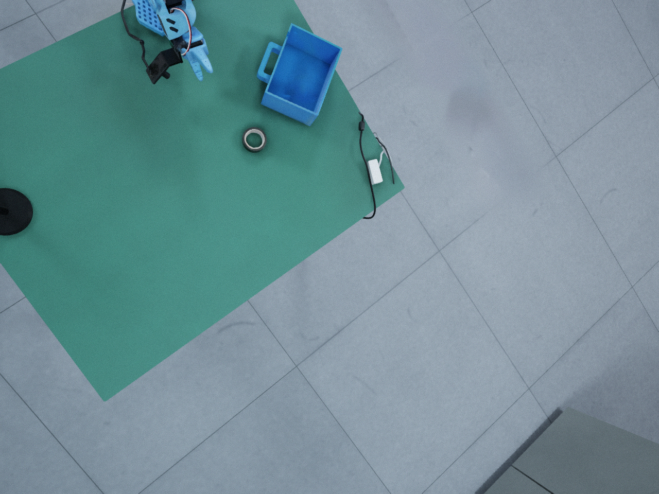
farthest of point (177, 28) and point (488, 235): point (488, 235)
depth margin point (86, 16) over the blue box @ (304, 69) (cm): 57
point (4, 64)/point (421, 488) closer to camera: point (4, 64)
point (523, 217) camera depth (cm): 201
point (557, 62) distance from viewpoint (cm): 210
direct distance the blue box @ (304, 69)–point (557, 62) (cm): 172
